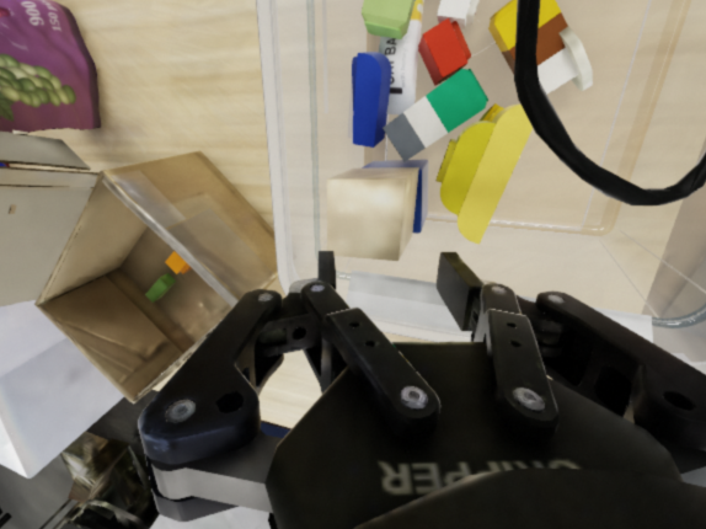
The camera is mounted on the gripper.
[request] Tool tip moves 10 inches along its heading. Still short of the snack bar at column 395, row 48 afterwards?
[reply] no
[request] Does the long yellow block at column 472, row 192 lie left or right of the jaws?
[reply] right
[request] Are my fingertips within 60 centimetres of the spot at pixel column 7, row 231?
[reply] yes
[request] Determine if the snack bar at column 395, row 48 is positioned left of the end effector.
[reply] no
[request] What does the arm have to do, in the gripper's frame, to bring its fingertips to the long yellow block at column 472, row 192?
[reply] 6.9 centimetres right; 2.0 centimetres up; 6.4 centimetres forward
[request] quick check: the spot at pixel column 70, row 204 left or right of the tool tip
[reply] left
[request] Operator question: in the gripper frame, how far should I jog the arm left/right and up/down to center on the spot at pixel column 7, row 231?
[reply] 28.3 centimetres left; 1.7 centimetres down
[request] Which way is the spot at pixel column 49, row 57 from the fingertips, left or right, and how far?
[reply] 30.4 centimetres left
